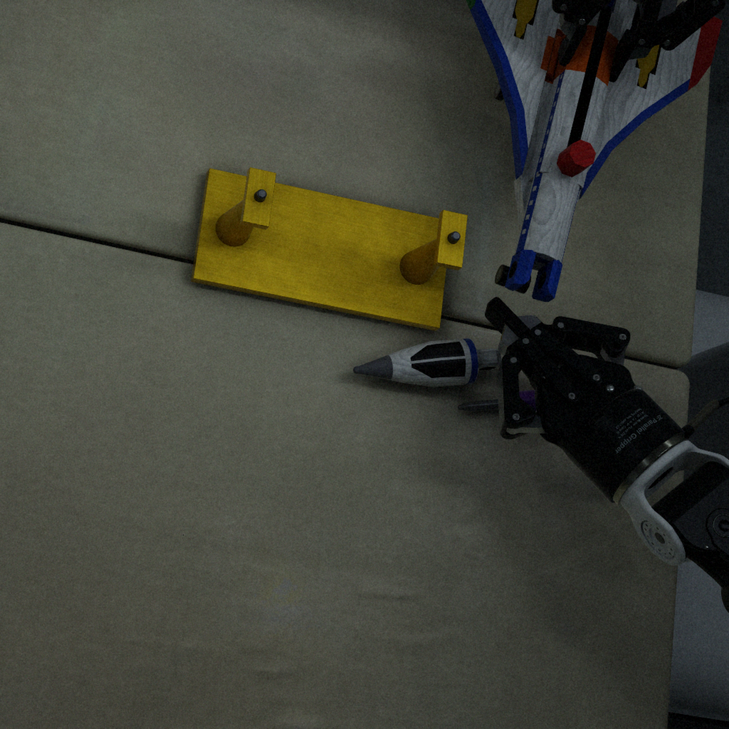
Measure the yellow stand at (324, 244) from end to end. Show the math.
Real size ≈ 20.1 cm
Endpoints: (200, 220), (446, 269)
Size in pixels = √((446 − 200)² + (269 − 220)²) = 251 px
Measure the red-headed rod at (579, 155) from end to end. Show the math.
Real size ≈ 3.0 cm
Endpoints: (559, 169), (592, 147)
Size in pixels = √((592 − 559)² + (169 − 147)²) = 40 px
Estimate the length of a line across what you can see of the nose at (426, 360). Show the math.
Real size ≈ 3.4 cm
Endpoints: (425, 342), (429, 386)
Size in pixels = √((429 − 425)² + (386 − 342)²) = 44 px
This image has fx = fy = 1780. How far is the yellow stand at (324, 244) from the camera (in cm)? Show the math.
Distance = focal length × real size ÷ size in pixels = 1780 × 20.1 ÷ 251 = 142.5 cm
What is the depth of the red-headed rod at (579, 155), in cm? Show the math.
Distance = focal length × real size ÷ size in pixels = 1780 × 3.0 ÷ 40 = 133.5 cm
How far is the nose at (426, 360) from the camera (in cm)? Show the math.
Distance = focal length × real size ÷ size in pixels = 1780 × 3.4 ÷ 44 = 137.5 cm
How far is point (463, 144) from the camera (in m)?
1.458
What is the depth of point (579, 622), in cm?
139.9
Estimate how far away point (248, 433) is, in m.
1.350
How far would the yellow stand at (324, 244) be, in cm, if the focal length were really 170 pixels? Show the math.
Distance = focal length × real size ÷ size in pixels = 170 × 20.1 ÷ 251 = 13.6 cm
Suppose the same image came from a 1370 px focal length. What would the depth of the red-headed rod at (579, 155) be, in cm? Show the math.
Distance = focal length × real size ÷ size in pixels = 1370 × 3.0 ÷ 40 = 102.8 cm
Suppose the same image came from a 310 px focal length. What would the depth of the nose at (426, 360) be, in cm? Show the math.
Distance = focal length × real size ÷ size in pixels = 310 × 3.4 ÷ 44 = 24.0 cm
